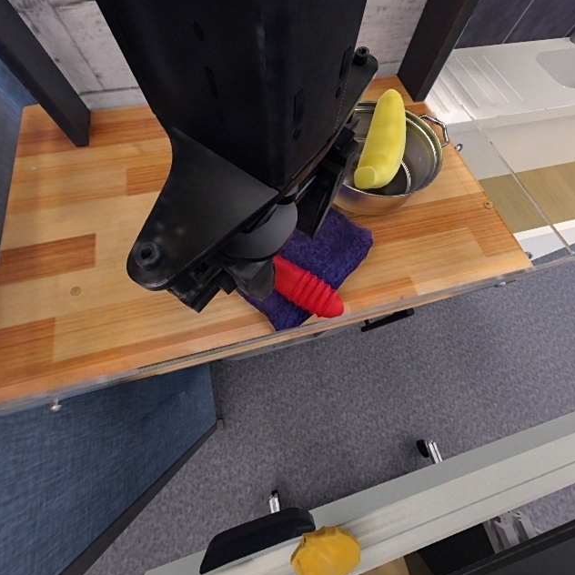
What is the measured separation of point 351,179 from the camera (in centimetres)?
19.2

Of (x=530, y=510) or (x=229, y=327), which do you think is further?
(x=530, y=510)

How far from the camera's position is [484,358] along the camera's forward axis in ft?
2.425

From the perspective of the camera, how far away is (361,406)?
676mm

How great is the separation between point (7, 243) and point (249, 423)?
66.3cm

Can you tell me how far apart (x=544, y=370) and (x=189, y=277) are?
1160 millimetres

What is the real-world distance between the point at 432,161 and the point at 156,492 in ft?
1.704

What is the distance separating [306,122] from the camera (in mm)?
46

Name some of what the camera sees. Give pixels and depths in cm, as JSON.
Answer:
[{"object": "banana", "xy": [380, 137], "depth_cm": 16.8}, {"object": "fork", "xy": [308, 286], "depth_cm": 13.7}]

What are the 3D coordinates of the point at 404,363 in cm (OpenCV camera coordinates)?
(39.0, 25.5, 72.4)

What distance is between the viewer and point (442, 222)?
0.184m

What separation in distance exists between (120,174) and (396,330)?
81.3cm

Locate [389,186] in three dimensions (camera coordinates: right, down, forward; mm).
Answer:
(90, -88, 192)

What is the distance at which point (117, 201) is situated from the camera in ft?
0.584

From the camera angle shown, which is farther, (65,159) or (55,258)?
(65,159)

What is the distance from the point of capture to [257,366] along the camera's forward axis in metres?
0.703

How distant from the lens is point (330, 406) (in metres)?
0.673

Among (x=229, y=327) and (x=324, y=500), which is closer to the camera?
(x=229, y=327)
